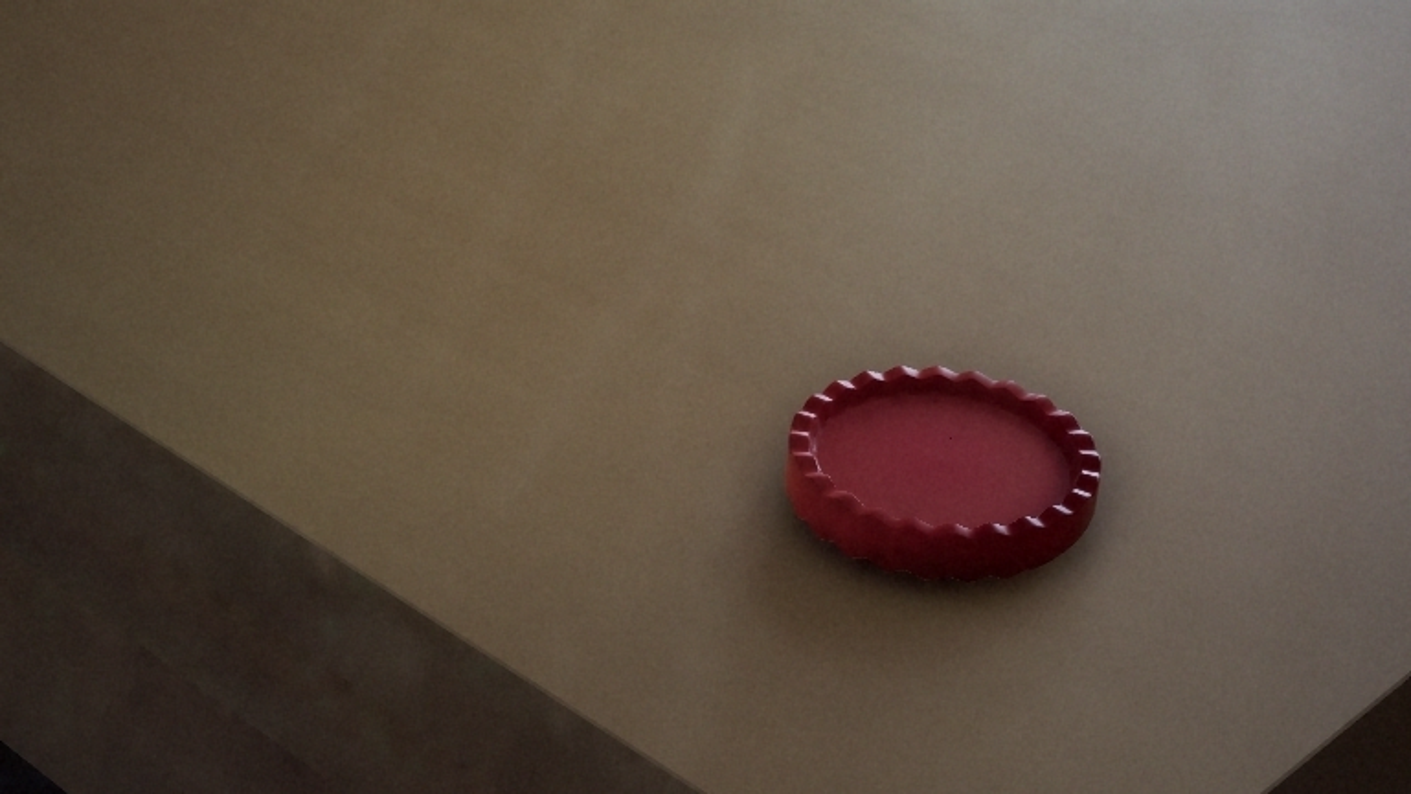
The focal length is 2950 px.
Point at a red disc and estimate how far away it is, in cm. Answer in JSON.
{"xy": [983, 482], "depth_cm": 31.1}
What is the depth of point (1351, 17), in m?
0.41
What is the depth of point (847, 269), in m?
0.35
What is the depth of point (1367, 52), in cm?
39.6
